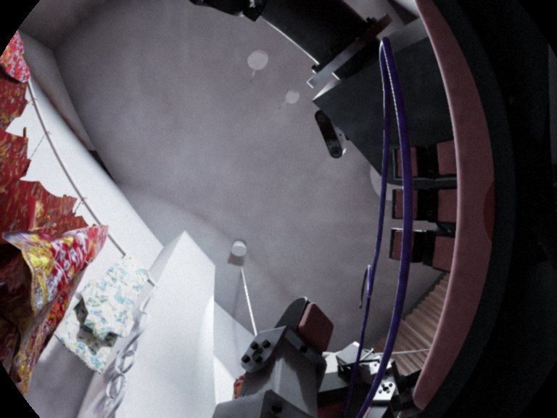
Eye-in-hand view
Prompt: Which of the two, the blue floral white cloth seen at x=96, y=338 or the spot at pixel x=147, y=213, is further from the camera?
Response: the spot at pixel x=147, y=213

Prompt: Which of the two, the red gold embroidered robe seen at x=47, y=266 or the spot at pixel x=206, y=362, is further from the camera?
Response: the spot at pixel x=206, y=362

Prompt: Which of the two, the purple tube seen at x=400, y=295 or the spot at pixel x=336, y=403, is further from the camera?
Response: the spot at pixel x=336, y=403

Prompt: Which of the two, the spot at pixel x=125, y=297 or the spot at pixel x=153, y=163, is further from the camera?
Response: the spot at pixel x=153, y=163

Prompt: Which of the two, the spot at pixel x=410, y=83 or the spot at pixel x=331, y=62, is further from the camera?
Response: the spot at pixel x=331, y=62

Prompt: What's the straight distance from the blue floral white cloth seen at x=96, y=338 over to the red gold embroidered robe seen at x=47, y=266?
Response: 397 mm

